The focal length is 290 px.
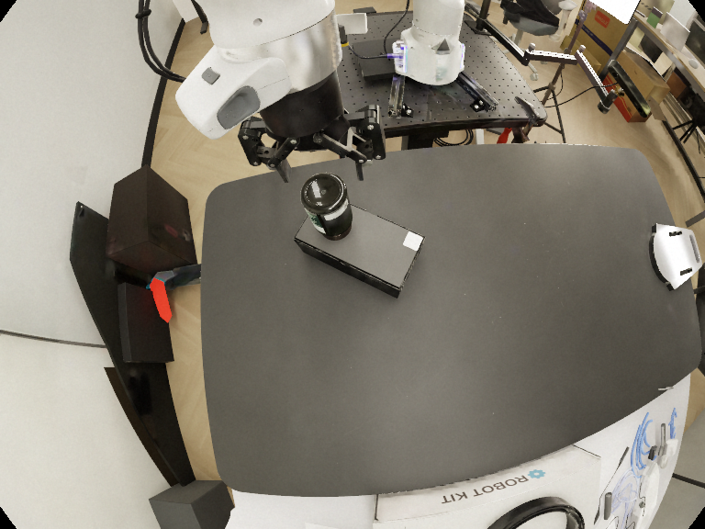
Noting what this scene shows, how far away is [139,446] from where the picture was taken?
0.922 metres

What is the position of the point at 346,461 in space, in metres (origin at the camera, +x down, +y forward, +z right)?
(0.354, 0.449, -0.011)

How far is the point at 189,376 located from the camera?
4.067ft

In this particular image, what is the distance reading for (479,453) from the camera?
1.400 feet

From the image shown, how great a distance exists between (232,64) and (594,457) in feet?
2.430

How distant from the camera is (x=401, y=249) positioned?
46.8 centimetres

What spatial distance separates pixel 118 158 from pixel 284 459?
1.849 m

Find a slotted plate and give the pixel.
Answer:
(674, 253)

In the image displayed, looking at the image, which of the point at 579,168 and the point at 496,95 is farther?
the point at 496,95

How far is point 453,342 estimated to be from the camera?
0.492m

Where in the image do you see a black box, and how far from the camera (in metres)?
[386,289], 0.498 metres

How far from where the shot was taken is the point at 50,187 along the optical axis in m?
0.779

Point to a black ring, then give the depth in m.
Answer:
(522,512), 0.293 m

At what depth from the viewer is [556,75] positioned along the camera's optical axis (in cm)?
109.8

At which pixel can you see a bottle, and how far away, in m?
(321,195), 0.381 m

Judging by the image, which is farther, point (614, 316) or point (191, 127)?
point (191, 127)

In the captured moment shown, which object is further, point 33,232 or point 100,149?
point 100,149

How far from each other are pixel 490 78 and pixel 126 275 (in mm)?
1693

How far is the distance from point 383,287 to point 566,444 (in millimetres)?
506

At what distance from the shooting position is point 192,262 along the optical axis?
1.345 meters

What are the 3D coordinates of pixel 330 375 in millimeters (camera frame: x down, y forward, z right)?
(196, 497, -38)
